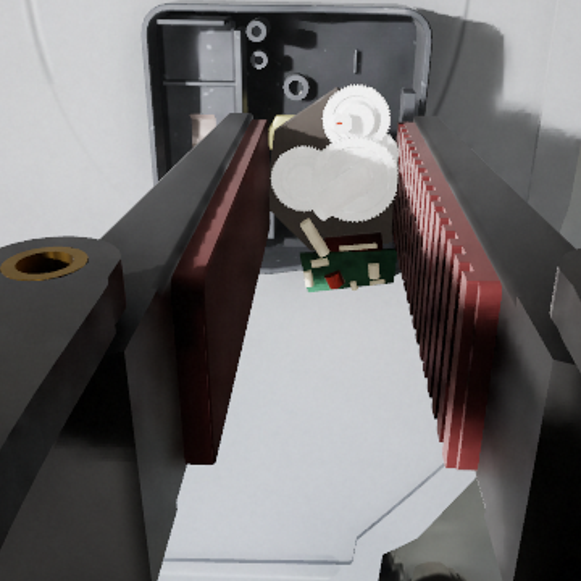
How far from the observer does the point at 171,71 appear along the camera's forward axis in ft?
0.46

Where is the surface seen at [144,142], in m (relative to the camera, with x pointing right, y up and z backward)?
(-0.034, 0.034, -0.156)

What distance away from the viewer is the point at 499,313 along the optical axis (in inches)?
2.35

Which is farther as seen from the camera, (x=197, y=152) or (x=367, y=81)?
(x=367, y=81)

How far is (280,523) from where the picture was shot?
20.6 centimetres

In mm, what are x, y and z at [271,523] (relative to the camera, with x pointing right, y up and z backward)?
(-6, -70, -206)

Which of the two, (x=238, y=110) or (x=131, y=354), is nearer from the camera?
(x=131, y=354)

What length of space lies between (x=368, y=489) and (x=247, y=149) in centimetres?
12.9

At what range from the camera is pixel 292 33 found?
13.8cm

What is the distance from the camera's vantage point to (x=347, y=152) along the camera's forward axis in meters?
0.12

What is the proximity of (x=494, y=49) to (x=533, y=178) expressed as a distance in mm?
32

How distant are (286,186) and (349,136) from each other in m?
0.01

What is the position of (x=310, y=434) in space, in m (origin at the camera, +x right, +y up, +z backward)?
(0.006, -0.041, -0.191)

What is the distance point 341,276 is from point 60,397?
91 millimetres

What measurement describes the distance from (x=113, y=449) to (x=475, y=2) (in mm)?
126

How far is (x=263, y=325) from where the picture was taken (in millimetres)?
176

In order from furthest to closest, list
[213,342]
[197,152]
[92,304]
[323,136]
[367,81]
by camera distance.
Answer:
1. [367,81]
2. [323,136]
3. [197,152]
4. [213,342]
5. [92,304]

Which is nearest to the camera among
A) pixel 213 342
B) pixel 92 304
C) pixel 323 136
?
pixel 92 304

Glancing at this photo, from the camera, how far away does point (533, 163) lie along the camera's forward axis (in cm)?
15.4

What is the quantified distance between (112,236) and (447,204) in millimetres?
39

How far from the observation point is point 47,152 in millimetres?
158

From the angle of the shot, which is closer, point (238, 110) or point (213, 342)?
point (213, 342)

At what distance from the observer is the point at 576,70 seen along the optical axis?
14.4 centimetres
